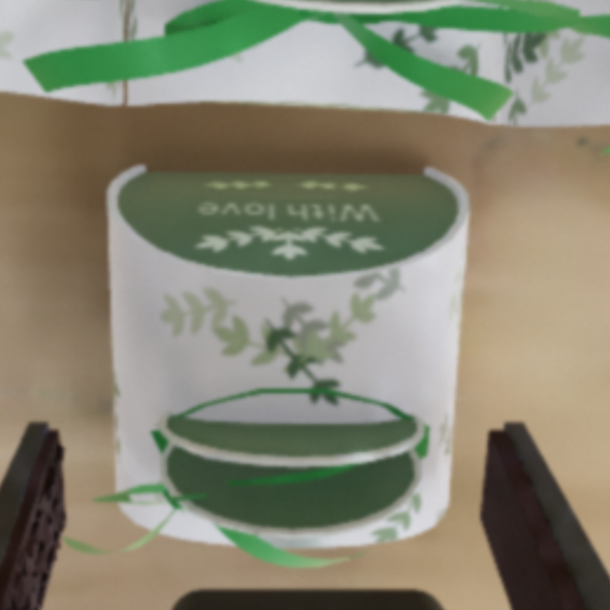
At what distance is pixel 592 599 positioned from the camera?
15.0 centimetres

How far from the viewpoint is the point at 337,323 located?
0.610 ft

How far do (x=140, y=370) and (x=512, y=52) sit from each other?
9.4 cm

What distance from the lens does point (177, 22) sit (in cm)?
15.6

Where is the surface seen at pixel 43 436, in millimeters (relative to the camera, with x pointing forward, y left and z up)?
(187, 46, -23)

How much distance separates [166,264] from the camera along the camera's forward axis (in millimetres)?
191

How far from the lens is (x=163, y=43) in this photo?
6.10 inches

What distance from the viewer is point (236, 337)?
185 mm

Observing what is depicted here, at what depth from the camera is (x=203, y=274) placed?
0.188 metres

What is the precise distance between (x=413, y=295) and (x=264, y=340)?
0.028 meters

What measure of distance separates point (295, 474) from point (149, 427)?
31 mm

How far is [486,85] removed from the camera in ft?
0.559

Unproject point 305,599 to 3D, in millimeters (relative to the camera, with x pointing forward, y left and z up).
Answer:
(90, 0, -24)

